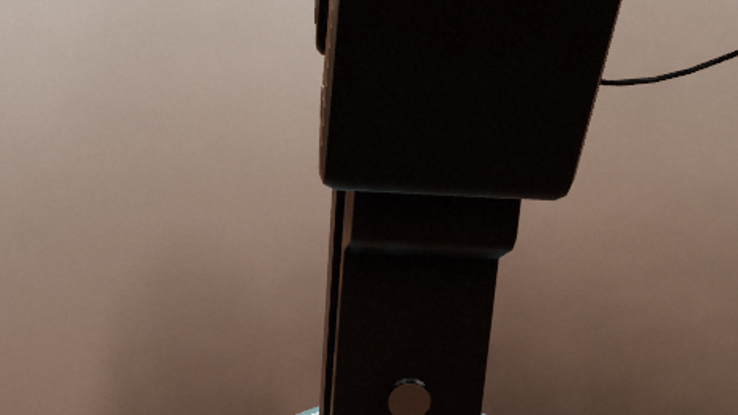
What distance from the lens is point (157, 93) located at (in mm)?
484

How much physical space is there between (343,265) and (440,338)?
0.052ft

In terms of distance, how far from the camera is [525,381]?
351 mm

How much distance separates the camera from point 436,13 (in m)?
0.169

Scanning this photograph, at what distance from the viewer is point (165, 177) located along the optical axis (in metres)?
0.432

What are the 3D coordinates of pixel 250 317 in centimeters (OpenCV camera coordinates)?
(-2.4, 2.2, 36.8)

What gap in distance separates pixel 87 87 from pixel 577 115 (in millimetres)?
320

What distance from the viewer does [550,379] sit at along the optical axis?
13.87 inches

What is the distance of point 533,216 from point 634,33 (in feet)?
0.502

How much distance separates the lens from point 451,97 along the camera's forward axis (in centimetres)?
17.9

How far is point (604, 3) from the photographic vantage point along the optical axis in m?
0.168

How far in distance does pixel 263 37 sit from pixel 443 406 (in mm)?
315

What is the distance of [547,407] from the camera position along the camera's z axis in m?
0.342

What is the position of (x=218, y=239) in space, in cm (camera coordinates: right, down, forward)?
(-3.3, 0.7, 40.2)

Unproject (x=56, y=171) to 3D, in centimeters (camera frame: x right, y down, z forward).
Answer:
(-7.4, -0.9, 43.1)

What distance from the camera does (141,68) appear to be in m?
0.502
